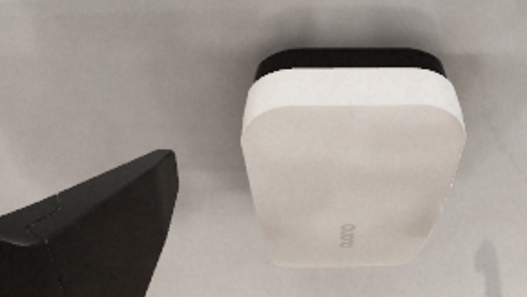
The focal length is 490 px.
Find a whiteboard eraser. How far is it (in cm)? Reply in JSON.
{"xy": [349, 113], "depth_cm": 11.9}
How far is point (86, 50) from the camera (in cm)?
13.8
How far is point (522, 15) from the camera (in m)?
0.13
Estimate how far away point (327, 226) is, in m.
0.15
